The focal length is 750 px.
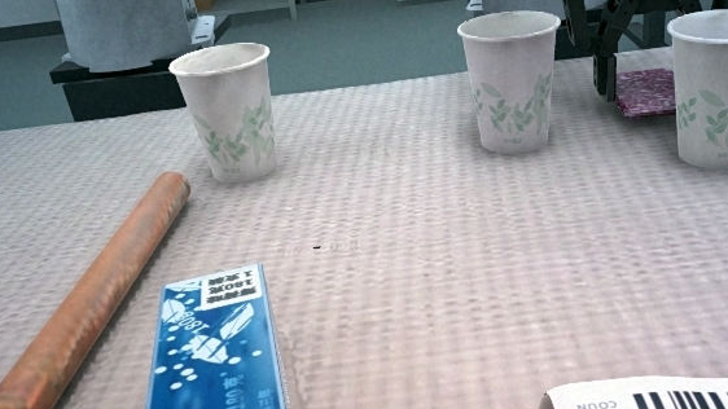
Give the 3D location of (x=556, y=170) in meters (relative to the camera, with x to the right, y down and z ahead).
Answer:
(0.133, -0.024, 0.515)

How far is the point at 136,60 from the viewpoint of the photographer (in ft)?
2.908

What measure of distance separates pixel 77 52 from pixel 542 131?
609 mm

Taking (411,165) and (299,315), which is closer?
(299,315)

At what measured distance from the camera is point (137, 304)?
43.7cm

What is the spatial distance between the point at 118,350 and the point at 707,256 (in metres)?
0.316

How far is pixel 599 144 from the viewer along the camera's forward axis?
54.3 centimetres

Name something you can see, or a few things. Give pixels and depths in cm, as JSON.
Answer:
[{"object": "blue long box", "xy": [229, 360], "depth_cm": 29.0}, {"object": "brown wooden rod", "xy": [56, 356], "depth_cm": 36.4}, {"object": "white paper cup", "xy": [709, 89], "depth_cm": 45.6}]

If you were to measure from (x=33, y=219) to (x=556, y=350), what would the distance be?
1.314ft

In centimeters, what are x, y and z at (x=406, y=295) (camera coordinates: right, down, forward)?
(2.3, 4.9, 40.5)

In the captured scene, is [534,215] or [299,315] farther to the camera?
[534,215]

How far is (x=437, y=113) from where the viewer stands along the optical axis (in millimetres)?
645

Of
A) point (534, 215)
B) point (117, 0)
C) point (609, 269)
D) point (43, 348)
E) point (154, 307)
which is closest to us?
point (43, 348)

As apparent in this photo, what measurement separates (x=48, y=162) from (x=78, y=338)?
0.332m

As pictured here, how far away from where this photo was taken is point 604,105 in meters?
0.608

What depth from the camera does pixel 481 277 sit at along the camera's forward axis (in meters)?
0.410

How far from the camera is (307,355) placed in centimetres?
37.1

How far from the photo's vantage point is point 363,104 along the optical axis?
0.692 meters
